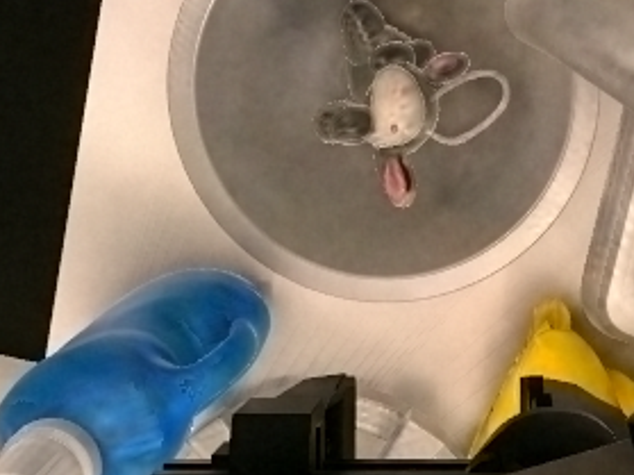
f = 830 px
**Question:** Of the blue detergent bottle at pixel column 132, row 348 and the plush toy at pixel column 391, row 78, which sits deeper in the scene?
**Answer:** plush toy

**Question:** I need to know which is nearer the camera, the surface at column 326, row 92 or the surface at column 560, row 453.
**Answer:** surface at column 560, row 453

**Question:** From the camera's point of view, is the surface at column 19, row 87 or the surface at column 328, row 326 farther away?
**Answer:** surface at column 19, row 87

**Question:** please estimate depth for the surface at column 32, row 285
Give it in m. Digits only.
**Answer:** 0.910

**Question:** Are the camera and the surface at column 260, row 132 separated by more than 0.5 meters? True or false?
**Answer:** false

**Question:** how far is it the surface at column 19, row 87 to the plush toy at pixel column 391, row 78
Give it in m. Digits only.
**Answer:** 0.644

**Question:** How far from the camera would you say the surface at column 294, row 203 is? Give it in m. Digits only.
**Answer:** 0.350

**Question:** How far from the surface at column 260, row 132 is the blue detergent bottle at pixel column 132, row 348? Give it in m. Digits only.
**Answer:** 0.125

